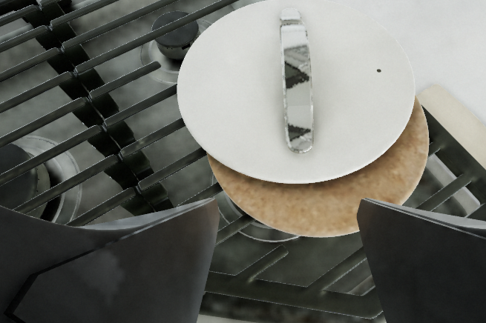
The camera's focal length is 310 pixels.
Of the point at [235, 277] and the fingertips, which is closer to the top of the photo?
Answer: The fingertips
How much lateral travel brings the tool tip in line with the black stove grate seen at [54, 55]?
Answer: Left 21.9cm
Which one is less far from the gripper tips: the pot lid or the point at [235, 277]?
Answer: The point at [235, 277]
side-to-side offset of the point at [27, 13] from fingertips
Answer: Left 26.1cm
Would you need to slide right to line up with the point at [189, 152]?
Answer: No
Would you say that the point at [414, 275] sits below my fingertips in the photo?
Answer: Yes
